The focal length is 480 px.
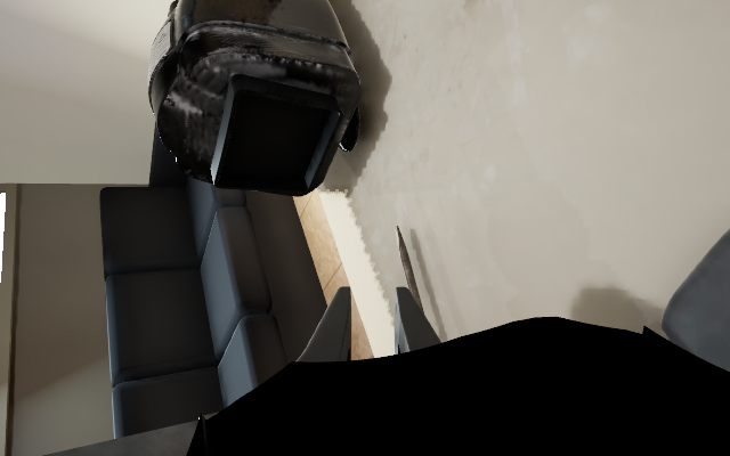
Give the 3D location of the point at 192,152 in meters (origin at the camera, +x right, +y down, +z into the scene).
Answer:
(-0.104, -0.045, 0.289)

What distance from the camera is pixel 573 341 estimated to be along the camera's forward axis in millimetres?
17

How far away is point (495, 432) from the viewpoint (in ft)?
0.059

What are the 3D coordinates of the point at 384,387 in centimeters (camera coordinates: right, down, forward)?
(0.1, 0.6, 1.8)

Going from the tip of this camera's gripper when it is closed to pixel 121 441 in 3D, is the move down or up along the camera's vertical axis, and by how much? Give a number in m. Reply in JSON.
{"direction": "down", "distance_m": 0.178}

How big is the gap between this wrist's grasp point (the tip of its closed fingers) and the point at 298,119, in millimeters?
180

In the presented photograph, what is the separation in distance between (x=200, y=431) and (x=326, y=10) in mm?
317

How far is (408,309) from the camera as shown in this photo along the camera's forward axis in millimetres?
114

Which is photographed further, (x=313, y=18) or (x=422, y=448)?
(x=313, y=18)

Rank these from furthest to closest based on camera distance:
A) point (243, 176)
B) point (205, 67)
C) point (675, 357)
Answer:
point (243, 176) → point (205, 67) → point (675, 357)

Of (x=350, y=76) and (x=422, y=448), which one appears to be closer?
(x=422, y=448)

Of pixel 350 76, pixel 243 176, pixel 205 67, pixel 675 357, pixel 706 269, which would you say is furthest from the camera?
pixel 243 176

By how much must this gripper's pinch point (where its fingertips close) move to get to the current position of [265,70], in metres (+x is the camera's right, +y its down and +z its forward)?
(-0.056, -0.105, 0.128)

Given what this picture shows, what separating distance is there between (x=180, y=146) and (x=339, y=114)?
9.6 cm

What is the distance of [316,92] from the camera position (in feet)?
0.902

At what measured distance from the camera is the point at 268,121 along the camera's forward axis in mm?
281

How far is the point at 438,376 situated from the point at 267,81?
26.3cm

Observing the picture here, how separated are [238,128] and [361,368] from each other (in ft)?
0.913

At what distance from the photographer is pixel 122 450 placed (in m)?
0.443

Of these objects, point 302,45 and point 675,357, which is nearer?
point 675,357

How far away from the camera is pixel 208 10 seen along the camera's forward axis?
0.261 m

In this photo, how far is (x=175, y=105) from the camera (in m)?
0.262

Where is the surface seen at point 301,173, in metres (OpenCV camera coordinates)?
(-0.042, -0.036, 0.322)

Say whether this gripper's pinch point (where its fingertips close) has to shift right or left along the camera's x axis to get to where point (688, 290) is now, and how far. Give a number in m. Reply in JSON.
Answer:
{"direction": "right", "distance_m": 0.076}

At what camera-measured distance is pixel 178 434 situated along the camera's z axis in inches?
18.44

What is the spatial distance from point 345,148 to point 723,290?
9.71 inches

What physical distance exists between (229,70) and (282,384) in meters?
0.263
